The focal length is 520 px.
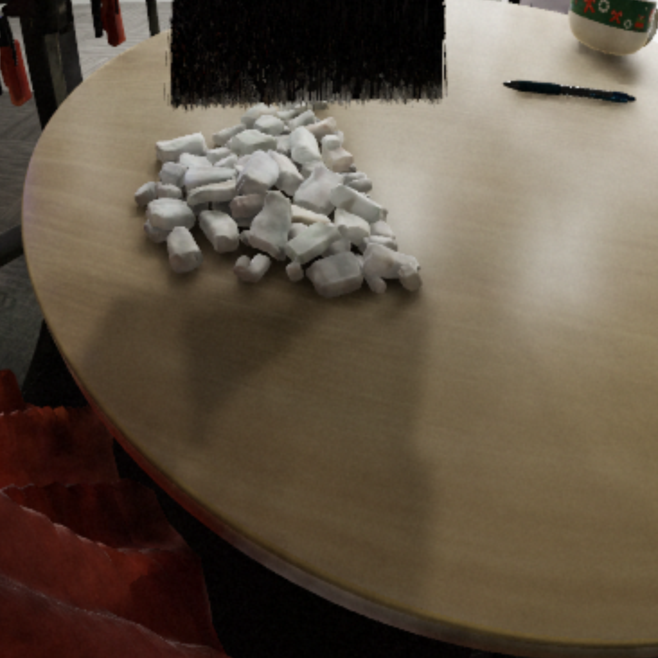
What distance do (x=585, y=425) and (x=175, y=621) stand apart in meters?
0.164

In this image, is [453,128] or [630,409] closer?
[630,409]

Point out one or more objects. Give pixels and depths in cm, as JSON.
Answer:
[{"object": "mug", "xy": [595, 20], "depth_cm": 50.7}]

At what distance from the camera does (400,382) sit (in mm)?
207

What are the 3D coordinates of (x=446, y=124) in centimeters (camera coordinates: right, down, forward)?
(8.9, -15.3, 36.7)

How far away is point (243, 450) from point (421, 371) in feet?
0.254

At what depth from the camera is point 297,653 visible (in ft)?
1.134

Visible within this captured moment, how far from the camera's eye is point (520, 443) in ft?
0.612

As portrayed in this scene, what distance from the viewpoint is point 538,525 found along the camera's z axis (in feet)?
0.536

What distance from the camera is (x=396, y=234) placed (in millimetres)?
272

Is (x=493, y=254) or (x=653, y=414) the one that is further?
(x=493, y=254)

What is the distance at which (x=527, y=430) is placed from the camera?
190mm

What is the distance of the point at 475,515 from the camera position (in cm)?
16.8

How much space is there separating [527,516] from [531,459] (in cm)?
2.4

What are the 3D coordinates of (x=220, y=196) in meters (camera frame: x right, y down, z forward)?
(-0.058, -0.068, 0.266)

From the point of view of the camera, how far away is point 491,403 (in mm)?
199

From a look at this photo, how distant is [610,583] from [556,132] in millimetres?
342
